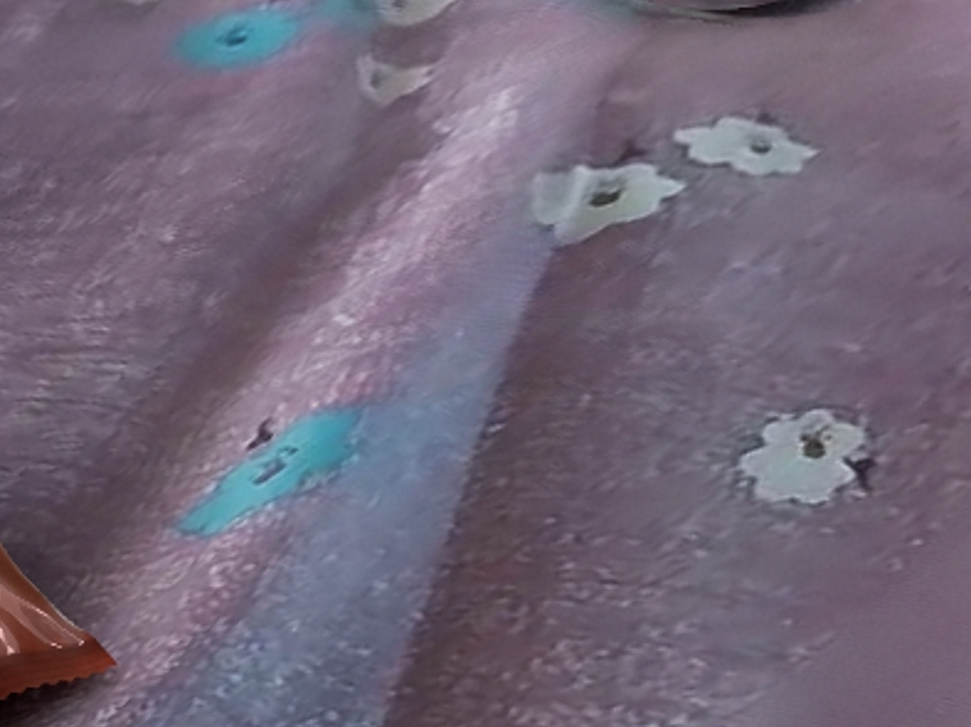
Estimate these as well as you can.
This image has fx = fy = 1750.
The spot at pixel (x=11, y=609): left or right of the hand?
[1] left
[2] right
1

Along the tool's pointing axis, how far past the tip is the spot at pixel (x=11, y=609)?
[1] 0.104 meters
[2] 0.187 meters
1

